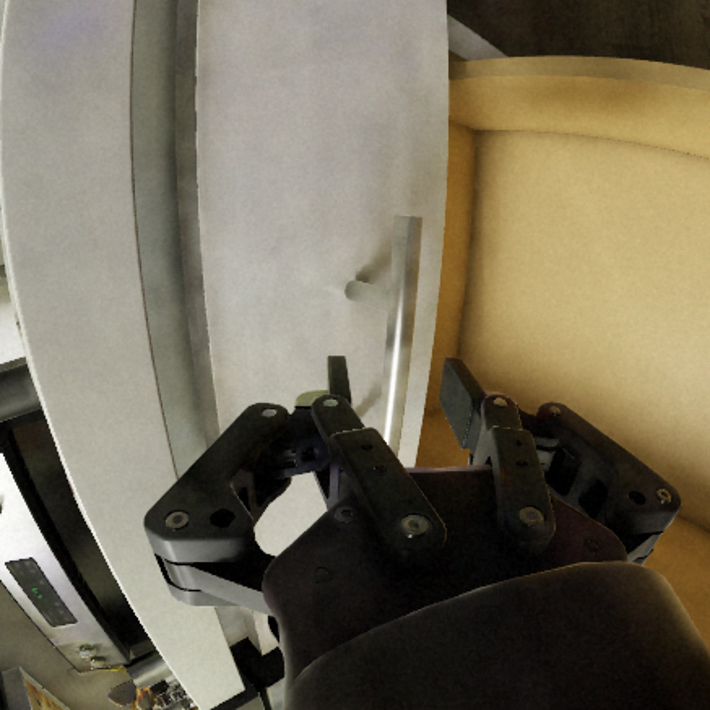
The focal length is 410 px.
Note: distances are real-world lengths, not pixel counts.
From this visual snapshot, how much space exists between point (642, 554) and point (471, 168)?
0.434m

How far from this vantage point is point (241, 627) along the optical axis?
0.253 meters

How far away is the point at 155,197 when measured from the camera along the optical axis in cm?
13.6

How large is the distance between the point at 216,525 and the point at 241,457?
0.022 m

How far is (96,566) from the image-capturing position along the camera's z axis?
67.4cm

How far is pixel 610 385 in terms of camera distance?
37.3 cm

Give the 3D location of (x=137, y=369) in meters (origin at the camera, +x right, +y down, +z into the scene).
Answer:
(-0.068, 0.004, 0.114)

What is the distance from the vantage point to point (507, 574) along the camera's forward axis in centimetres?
6.8

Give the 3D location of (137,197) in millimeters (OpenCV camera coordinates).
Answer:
(-81, -62, 131)

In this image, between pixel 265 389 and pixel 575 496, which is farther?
pixel 265 389

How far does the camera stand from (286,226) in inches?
6.05

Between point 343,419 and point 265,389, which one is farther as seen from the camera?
point 265,389

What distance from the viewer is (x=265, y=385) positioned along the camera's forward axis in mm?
171

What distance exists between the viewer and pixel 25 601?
1.752 ft

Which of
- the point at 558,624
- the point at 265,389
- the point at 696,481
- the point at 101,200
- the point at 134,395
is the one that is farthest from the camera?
the point at 696,481

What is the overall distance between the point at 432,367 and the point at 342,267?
322mm

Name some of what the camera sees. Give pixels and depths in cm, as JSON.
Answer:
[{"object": "dark water bottle", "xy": [15, 384], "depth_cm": 46.6}]

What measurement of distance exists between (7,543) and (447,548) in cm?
83.2
